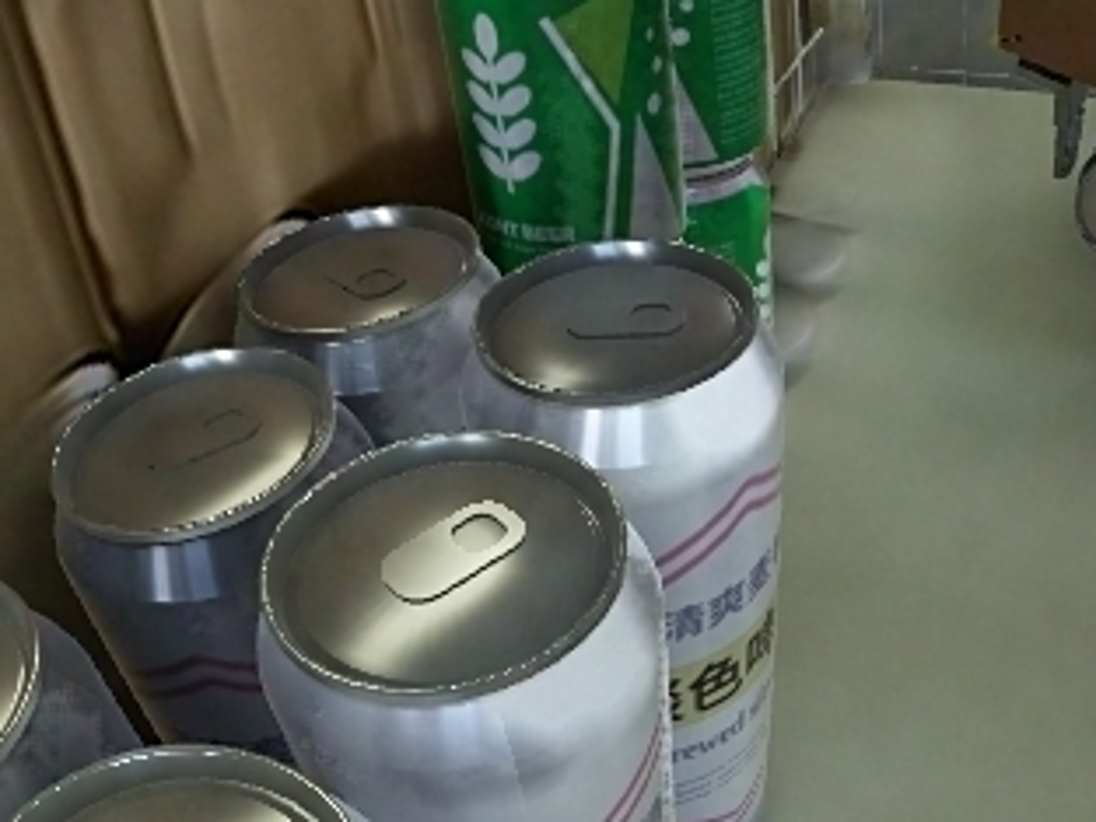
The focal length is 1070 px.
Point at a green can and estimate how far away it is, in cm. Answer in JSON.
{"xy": [569, 166], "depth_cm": 27.4}
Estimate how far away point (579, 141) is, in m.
0.27
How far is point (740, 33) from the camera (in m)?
0.32
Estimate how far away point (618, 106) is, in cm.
26.8
